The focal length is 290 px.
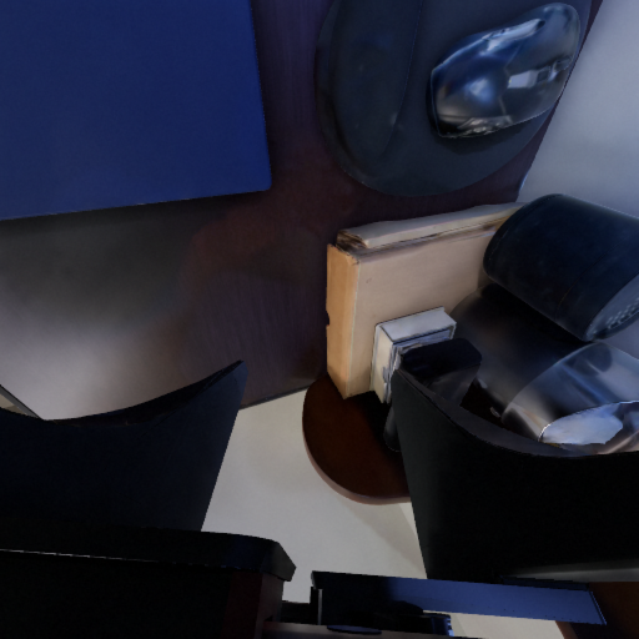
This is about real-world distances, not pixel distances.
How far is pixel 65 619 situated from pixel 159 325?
28.3 centimetres

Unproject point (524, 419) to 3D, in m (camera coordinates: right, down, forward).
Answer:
(0.182, 0.089, 0.255)

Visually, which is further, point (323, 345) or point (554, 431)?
point (323, 345)

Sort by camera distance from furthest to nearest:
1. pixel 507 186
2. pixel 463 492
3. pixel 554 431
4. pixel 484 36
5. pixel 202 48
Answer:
pixel 507 186
pixel 554 431
pixel 484 36
pixel 202 48
pixel 463 492

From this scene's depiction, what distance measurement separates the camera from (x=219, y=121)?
0.18 meters

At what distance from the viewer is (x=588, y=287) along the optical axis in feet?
0.70

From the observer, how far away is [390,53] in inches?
7.35

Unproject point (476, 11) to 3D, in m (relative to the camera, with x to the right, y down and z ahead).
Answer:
(0.110, -0.216, 0.202)

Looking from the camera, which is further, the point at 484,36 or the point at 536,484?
the point at 484,36

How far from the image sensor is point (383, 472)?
1.005 feet

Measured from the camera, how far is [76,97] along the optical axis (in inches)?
5.94

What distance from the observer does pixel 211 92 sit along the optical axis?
0.550 ft

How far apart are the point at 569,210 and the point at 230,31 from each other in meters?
0.28

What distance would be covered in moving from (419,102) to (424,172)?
56 mm

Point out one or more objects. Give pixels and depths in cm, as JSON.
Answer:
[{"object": "dark cylinder", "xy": [572, 282], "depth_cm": 22.4}, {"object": "flat cardboard box", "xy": [426, 272], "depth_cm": 28.0}, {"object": "small white box", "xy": [386, 340], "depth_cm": 29.4}, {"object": "computer mouse", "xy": [523, 51], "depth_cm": 19.5}]

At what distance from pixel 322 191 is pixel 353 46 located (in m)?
0.09

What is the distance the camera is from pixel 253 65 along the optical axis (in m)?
0.17

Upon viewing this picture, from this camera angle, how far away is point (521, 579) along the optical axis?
0.06 m
